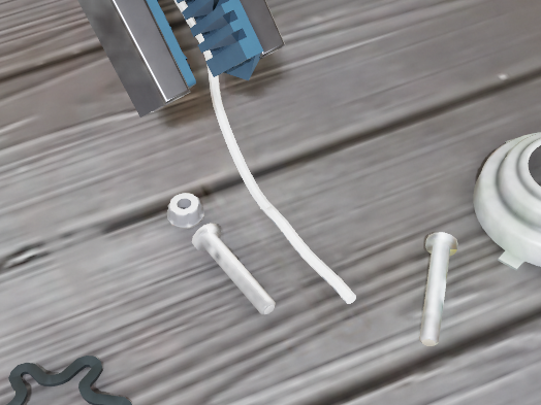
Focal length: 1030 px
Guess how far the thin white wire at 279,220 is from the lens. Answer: 10 inches
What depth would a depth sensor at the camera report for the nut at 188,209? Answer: 10 inches
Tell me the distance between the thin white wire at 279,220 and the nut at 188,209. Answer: 1 inch
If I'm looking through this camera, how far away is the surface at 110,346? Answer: 9 inches
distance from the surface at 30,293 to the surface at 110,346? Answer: 1 inch
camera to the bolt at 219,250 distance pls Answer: 9 inches
